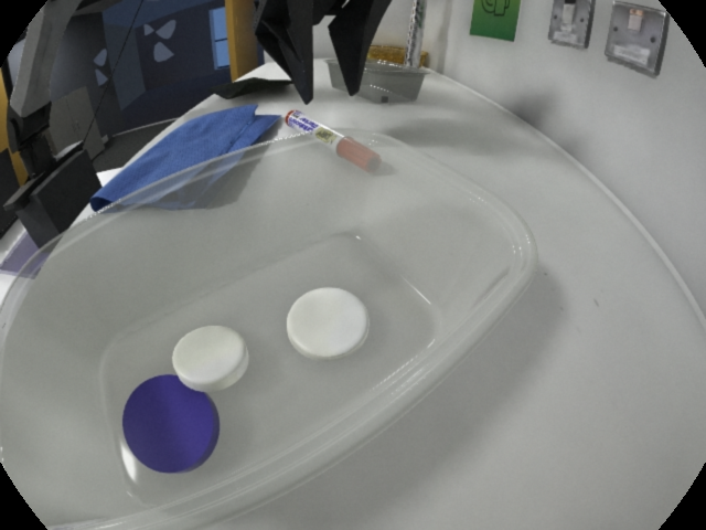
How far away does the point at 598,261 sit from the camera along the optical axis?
148 millimetres

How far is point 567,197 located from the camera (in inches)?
8.14

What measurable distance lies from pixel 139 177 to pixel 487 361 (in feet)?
0.92

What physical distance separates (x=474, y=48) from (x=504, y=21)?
138 mm

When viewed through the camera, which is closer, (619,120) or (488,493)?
(488,493)

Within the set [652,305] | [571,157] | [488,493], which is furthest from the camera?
[571,157]

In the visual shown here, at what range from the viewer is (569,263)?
0.14 m

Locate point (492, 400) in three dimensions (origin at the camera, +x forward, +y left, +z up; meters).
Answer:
(0.090, -0.054, -0.053)

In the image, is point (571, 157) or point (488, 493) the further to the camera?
point (571, 157)

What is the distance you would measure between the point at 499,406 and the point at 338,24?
280mm

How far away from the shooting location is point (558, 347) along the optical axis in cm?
10.4

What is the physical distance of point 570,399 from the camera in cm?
8.6

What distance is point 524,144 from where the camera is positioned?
0.29 metres

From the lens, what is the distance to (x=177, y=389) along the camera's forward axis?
78 millimetres

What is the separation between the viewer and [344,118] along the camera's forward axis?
0.957ft

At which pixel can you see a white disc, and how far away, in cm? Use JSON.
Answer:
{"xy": [212, 366], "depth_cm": 8.2}

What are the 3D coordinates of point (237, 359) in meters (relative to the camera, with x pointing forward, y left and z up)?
(0.087, 0.040, -0.033)

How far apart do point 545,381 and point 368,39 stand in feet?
0.80
